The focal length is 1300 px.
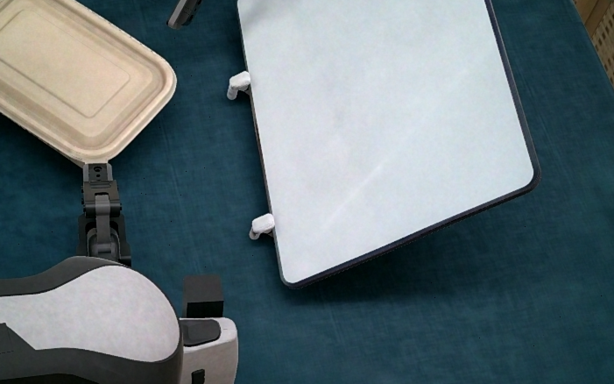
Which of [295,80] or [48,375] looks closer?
[48,375]

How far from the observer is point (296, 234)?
1.05 meters

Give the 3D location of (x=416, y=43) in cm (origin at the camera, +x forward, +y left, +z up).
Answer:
(105.5, -8.9, 12.0)

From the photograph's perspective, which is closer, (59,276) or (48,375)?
(48,375)

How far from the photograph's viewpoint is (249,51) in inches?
45.13

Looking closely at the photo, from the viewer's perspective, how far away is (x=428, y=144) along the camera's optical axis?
101.3 centimetres

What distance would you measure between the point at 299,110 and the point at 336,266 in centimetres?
15.2

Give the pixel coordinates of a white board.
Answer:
[416,100]

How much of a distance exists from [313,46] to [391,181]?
0.16m

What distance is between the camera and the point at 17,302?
0.68 m

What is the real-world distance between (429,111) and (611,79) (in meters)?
1.04

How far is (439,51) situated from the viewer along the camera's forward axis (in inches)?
40.96

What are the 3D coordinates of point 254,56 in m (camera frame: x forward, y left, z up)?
(1.141, 0.046, 0.119)

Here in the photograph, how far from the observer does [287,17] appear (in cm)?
113.8

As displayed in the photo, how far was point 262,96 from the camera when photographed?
1.12 metres

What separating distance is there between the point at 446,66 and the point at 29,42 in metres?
0.35

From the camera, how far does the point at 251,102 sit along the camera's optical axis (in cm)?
112.2

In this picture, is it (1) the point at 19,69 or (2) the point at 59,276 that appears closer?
(2) the point at 59,276
